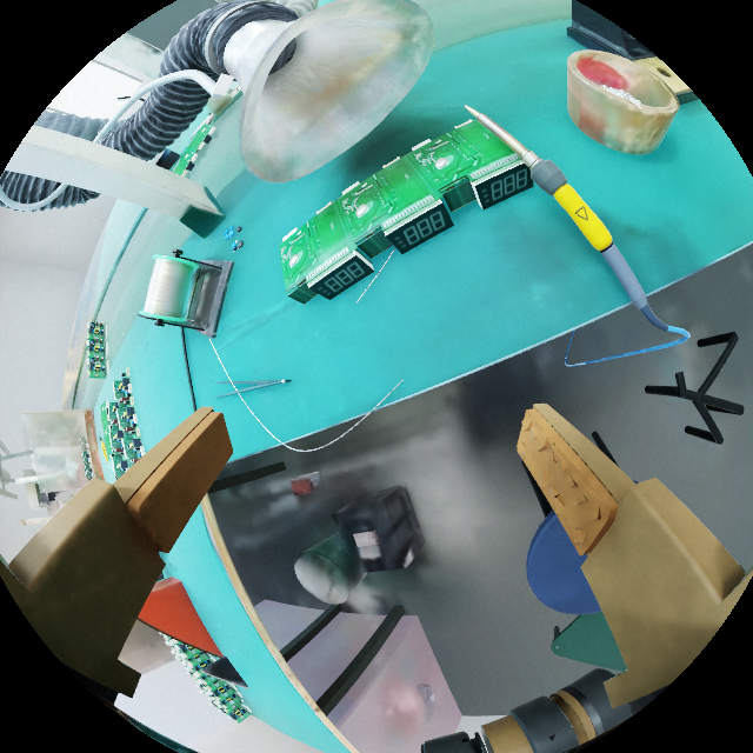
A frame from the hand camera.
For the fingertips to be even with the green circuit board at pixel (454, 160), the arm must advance 15.2 cm.
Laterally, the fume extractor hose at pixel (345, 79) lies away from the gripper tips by 2.8 cm left.
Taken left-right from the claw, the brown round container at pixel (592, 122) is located 16.3 cm right.
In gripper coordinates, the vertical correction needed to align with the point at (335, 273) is 3.3 cm up.
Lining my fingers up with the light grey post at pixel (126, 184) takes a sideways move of 27.6 cm left.
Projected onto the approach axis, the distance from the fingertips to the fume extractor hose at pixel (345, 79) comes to 18.4 cm.
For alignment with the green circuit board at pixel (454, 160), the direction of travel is right.
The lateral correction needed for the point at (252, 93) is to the left.
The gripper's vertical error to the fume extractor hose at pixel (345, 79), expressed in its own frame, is 21.8 cm up.
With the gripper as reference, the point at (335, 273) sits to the left.
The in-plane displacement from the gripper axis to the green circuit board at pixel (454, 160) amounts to 5.5 cm right and 12.0 cm up.
